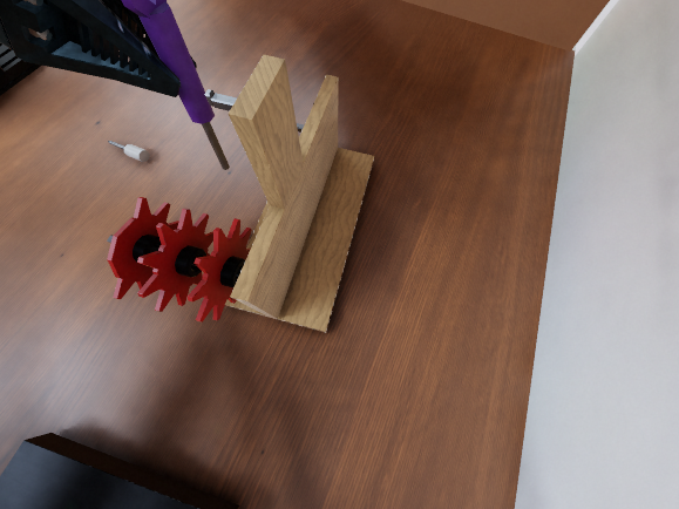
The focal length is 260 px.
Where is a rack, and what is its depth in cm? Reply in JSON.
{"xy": [306, 211], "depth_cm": 26.1}
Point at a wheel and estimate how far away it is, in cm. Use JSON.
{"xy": [169, 278], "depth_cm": 19.9}
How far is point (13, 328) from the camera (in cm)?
25.1
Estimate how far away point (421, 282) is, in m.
0.288
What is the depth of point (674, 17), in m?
0.264
